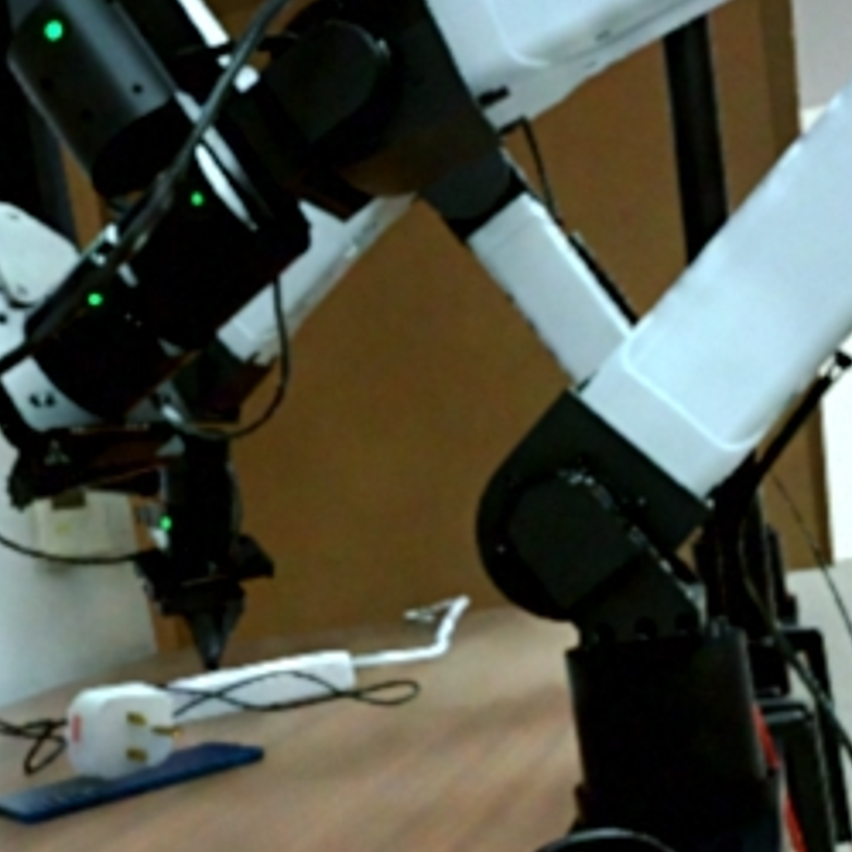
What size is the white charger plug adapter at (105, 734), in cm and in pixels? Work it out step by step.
True size ≈ 6.3 cm
Edges: (68, 739), (170, 726)
Apparent size = √((170 − 68)² + (739 − 726)²) = 103 px
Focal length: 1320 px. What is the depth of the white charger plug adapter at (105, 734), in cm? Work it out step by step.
Distance from the camera = focal length × true size ÷ apparent size = 1320 × 6.3 ÷ 103 = 80.7 cm
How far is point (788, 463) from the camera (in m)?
1.421
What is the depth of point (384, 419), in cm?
158.7
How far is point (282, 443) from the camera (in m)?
1.630
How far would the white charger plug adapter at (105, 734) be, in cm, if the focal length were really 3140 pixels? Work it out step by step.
Distance from the camera = focal length × true size ÷ apparent size = 3140 × 6.3 ÷ 103 = 192.1 cm
